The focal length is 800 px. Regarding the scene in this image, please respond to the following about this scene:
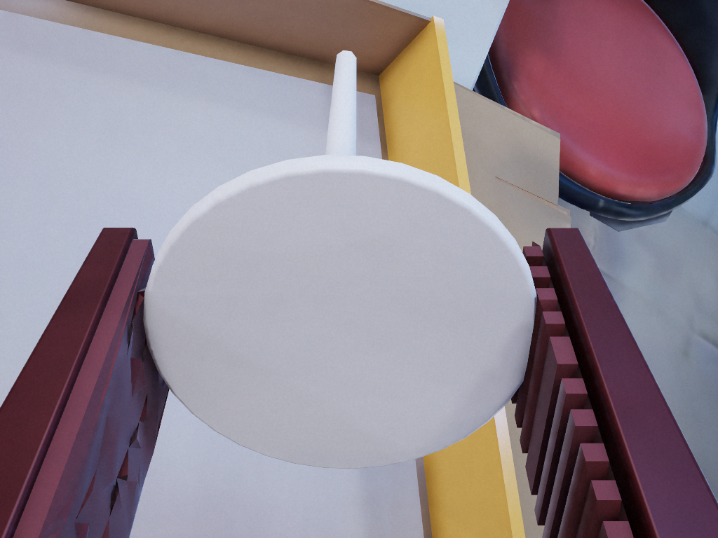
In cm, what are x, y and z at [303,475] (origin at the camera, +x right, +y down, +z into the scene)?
(-1.8, 6.7, 25.8)

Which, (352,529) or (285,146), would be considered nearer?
(352,529)

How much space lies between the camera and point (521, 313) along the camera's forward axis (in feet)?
0.287

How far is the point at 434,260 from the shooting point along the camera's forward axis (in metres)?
0.083

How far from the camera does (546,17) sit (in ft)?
2.840

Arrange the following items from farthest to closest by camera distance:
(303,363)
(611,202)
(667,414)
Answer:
(611,202) > (303,363) > (667,414)

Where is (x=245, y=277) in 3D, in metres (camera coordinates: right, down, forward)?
(-0.012, 0.001, 0.085)

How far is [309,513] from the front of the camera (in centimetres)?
25.4

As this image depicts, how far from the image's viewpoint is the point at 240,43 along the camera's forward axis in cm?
31.8

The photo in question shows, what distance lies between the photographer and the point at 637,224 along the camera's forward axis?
0.885 m

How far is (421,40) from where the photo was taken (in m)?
0.320

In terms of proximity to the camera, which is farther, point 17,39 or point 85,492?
point 17,39

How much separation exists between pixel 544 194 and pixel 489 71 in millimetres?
469

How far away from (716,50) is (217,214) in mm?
1019

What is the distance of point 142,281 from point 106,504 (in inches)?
0.98

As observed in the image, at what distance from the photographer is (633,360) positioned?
0.076 m
